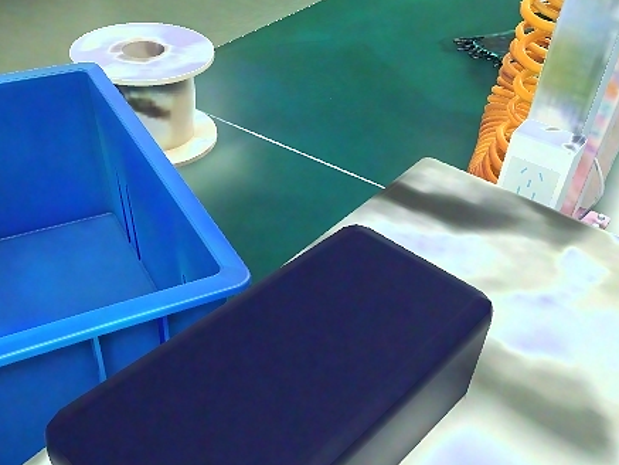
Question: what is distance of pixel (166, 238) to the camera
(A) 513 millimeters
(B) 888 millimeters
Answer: (A)

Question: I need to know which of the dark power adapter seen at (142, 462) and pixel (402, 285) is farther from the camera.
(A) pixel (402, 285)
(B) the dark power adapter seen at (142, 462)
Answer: (A)

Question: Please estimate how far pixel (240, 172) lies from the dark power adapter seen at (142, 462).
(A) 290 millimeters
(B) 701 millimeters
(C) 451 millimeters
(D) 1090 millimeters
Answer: (B)

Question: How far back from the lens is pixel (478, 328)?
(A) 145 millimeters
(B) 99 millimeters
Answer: (A)

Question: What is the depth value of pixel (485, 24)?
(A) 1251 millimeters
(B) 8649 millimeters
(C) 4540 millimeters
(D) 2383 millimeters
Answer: (A)

